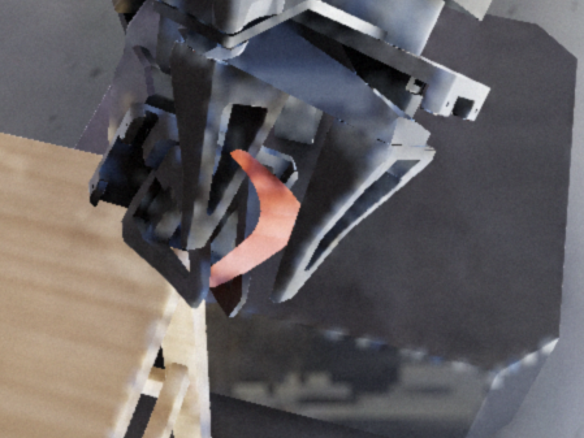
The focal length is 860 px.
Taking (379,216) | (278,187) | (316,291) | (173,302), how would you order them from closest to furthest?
1. (278,187)
2. (173,302)
3. (316,291)
4. (379,216)

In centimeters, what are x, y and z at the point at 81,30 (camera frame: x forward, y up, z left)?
(159.4, 34.8, 38.9)

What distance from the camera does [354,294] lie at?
0.94 metres

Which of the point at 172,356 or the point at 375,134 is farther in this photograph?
the point at 172,356

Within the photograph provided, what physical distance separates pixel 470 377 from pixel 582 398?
33.4 cm

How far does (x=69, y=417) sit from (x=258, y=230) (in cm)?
27.2

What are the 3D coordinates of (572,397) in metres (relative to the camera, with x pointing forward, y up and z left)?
(1.163, -0.244, -0.385)

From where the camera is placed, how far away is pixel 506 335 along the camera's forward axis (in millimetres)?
918

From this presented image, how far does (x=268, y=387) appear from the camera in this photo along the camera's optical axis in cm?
104.1

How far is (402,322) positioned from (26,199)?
1.397ft

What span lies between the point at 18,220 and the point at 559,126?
73.9cm

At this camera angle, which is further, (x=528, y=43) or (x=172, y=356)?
(x=528, y=43)

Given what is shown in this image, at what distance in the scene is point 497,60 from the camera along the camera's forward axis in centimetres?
120.8

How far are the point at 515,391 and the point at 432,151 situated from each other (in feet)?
2.42

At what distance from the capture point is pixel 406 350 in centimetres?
90.3

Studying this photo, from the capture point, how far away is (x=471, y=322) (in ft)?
3.04

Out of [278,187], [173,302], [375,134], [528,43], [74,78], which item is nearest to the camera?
[375,134]

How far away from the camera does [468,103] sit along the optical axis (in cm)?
29.9

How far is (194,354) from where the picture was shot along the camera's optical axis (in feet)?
2.79

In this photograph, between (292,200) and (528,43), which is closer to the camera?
(292,200)

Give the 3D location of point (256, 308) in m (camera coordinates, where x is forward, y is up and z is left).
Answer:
(0.924, -0.097, 0.038)

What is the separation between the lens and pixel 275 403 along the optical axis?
1068 mm

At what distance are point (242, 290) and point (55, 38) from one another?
1.28m
